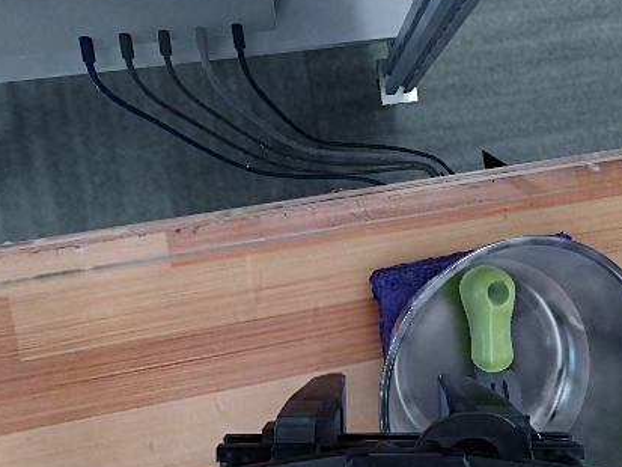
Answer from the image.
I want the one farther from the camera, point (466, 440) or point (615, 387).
Point (615, 387)
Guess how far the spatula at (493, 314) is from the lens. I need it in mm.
185 millimeters
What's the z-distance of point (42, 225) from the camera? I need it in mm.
747 millimeters
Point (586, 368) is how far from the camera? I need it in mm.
197 millimeters
